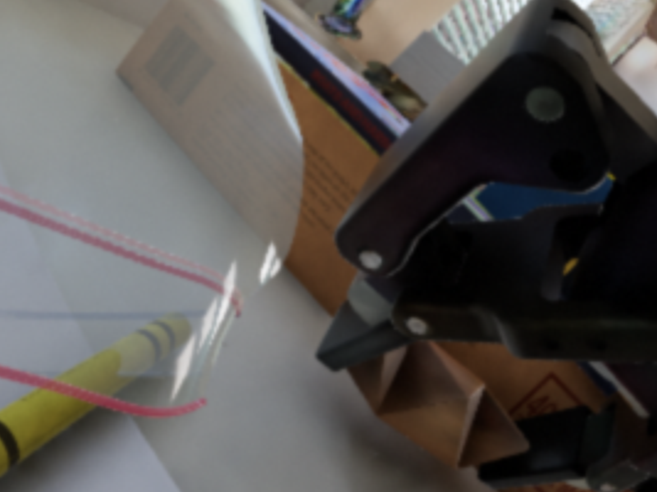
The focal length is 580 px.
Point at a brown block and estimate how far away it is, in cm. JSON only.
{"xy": [439, 382], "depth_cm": 15.8}
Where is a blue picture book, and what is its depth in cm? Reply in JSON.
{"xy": [353, 97], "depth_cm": 20.7}
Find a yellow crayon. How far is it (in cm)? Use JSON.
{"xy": [55, 412], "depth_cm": 7.9}
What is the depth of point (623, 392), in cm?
11.6
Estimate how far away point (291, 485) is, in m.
0.123
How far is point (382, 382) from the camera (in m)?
0.152
